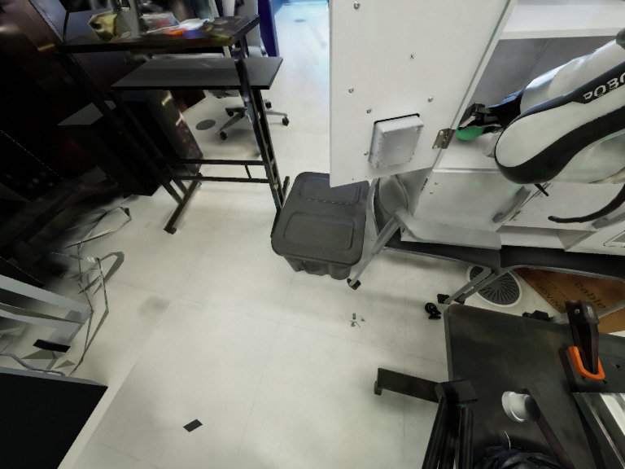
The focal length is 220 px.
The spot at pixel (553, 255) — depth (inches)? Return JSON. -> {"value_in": 29.2}
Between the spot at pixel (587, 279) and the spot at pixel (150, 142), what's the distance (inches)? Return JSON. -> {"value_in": 85.6}
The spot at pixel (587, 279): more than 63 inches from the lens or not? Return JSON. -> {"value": false}
